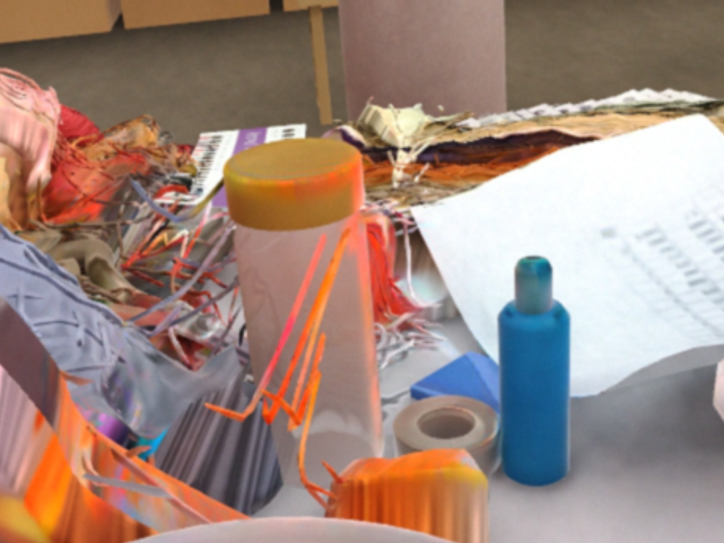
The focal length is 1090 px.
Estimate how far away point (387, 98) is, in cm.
101.3
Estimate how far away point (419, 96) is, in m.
1.003
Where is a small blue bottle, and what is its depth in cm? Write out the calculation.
Location: (546, 361)
Edges: (499, 392), (569, 392)
Size in the image = 569 − 499 = 70 px
Physical size ≈ 2.9 cm
Distance = focal length × physical size ÷ size in the image = 1090 × 2.9 ÷ 70 = 45.2 cm
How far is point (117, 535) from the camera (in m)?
0.288
